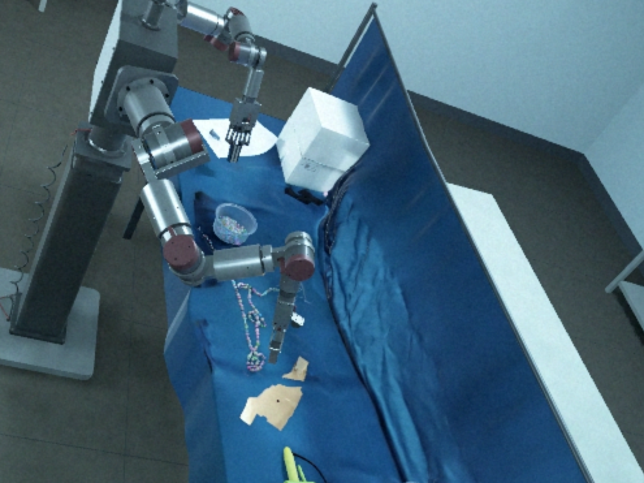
From where the picture was taken, the white box at pixel (x=316, y=133) is about 2.84 meters away.
From the lens, point (x=138, y=117) is about 1.97 meters away.
The tan strip at pixel (x=288, y=405) and the glue gun at pixel (x=293, y=481) sit about 0.24 meters from each other.
The range from the camera to the glue gun at pixel (x=293, y=481) is 1.98 meters.
Between the clear bowl at pixel (x=240, y=212) and the tan strip at pixel (x=288, y=405), the one more in the foreground is the tan strip.
Between point (x=228, y=344) and point (x=35, y=276), the one lying at greater depth is point (x=35, y=276).
Looking through the camera, point (x=55, y=108) is about 3.88 meters away.
